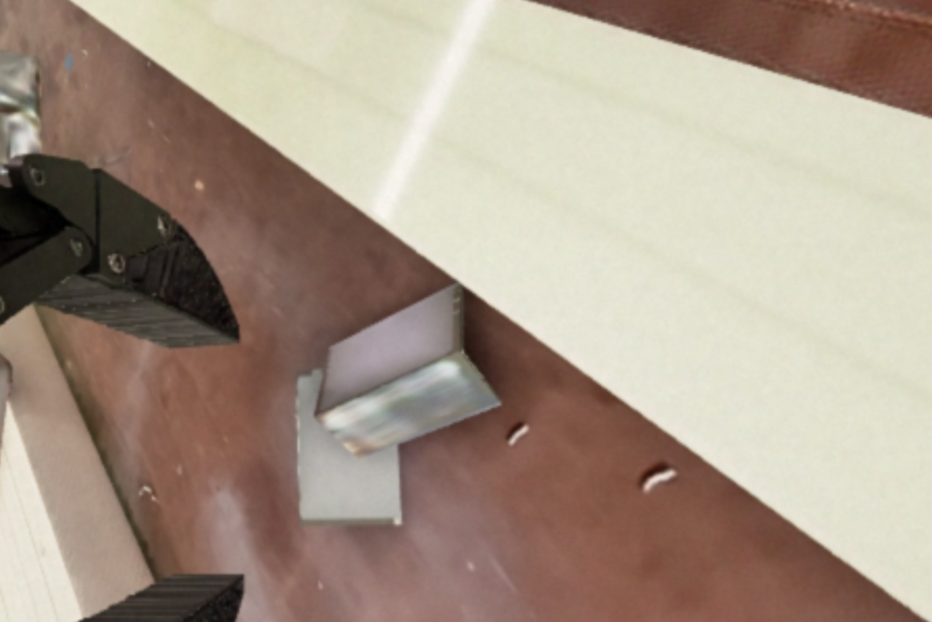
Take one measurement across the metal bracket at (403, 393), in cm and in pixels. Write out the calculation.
Actual size ≈ 4.4 cm
Opposite edges: (376, 322), (420, 434)
Apparent size = √((420 − 376)² + (434 − 322)²) = 120 px
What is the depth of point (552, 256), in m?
0.125
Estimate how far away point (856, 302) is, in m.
0.091
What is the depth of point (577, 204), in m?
0.122
